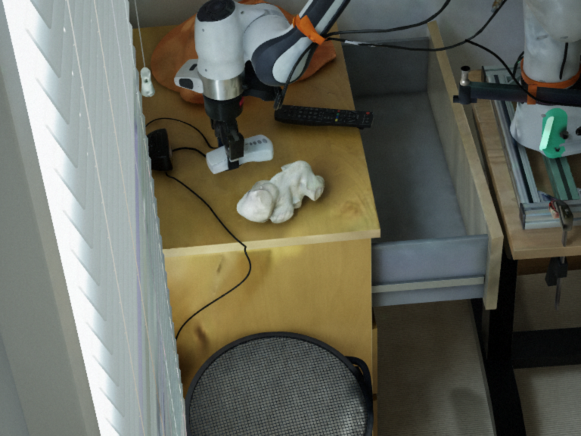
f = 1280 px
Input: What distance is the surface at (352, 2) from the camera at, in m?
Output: 3.15 m.
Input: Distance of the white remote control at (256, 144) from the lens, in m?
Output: 2.53 m.
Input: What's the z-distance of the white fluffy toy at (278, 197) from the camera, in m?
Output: 2.49 m.
